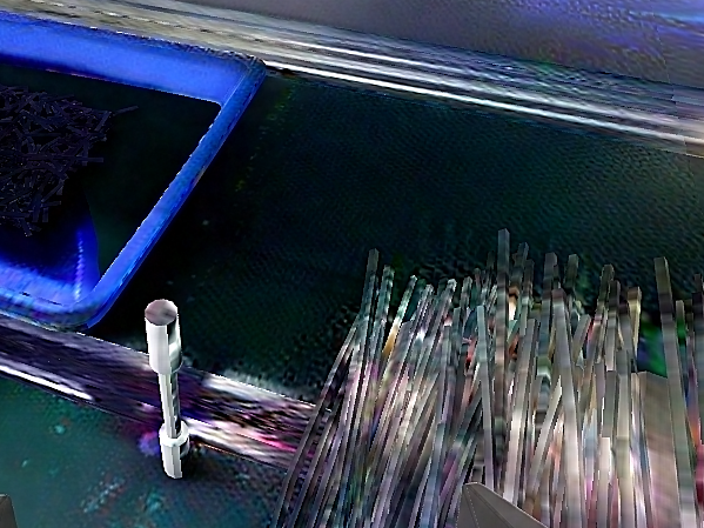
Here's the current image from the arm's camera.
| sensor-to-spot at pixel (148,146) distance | 45.6 centimeters. |
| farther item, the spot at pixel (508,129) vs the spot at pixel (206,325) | The spot at pixel (508,129). |
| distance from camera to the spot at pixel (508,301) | 33.5 centimeters. |
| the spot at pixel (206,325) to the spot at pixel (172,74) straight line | 26.6 centimeters. |
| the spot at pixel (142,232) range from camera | 35.3 centimeters. |
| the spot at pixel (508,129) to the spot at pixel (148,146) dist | 31.4 centimeters. |
